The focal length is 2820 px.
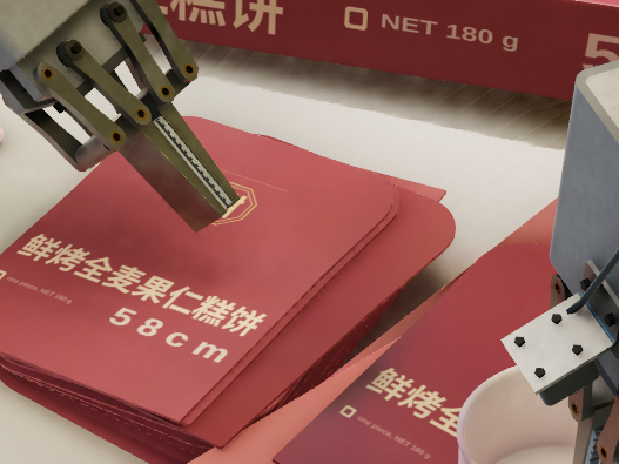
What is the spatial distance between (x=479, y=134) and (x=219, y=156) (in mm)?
147

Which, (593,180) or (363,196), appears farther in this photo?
(363,196)

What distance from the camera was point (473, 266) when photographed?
1.369 meters

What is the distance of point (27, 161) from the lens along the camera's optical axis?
4.813ft

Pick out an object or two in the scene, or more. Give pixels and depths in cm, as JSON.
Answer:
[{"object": "flat maroon card", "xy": [403, 251], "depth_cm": 137.3}]

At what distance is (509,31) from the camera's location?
1.466 metres

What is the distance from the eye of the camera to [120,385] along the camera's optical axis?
1.309m

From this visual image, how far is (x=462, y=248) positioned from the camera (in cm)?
143.1

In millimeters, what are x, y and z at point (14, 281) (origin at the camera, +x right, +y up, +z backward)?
(-145, -24, -1380)

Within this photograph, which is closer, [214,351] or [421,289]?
[214,351]

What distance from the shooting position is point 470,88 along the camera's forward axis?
1522 millimetres

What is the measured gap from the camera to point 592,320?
3.392ft

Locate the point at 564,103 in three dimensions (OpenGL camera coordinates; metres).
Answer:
(0.137, 0.069, -1.515)

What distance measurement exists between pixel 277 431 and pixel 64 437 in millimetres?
109

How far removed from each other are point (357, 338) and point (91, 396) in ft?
0.465

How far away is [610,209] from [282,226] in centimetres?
40.5

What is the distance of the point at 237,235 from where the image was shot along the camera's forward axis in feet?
4.560
